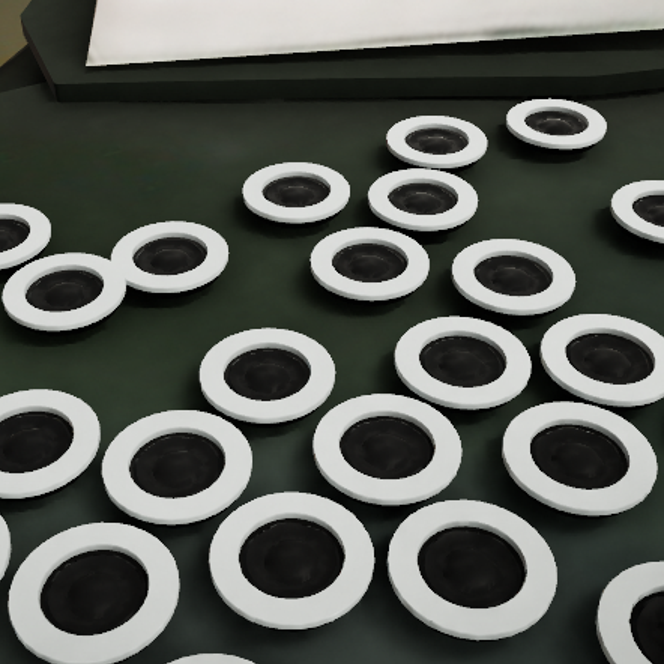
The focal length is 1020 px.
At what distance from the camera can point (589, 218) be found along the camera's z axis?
0.26 metres

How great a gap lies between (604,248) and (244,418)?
0.11m

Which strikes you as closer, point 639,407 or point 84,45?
point 639,407

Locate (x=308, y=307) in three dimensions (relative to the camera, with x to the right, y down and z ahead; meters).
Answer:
(-0.005, -0.006, 0.229)

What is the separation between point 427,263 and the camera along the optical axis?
0.23 m

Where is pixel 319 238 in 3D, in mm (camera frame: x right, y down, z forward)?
(-3, -23, 251)

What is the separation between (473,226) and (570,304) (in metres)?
0.04

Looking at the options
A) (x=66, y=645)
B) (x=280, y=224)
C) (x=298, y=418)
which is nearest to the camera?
(x=66, y=645)

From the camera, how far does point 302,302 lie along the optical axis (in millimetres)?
231

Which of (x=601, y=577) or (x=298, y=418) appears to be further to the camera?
(x=298, y=418)

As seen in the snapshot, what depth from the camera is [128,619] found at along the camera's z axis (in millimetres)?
158

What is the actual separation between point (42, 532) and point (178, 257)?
0.254 feet

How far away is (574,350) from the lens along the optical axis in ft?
0.69

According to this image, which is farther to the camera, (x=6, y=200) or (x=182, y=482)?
(x=6, y=200)

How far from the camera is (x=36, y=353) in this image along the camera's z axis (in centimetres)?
21.5

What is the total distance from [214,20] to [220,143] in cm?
4.3

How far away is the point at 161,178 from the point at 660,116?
0.477 feet

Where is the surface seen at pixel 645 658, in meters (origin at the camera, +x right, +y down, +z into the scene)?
(0.046, 0.048, 0.154)

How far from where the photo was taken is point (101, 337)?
220mm

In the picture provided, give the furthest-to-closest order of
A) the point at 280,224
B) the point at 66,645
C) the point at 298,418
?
the point at 280,224 > the point at 298,418 > the point at 66,645

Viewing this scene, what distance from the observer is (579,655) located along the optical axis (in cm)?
16.2

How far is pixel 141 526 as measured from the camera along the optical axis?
18.0cm

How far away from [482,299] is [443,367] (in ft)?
0.07
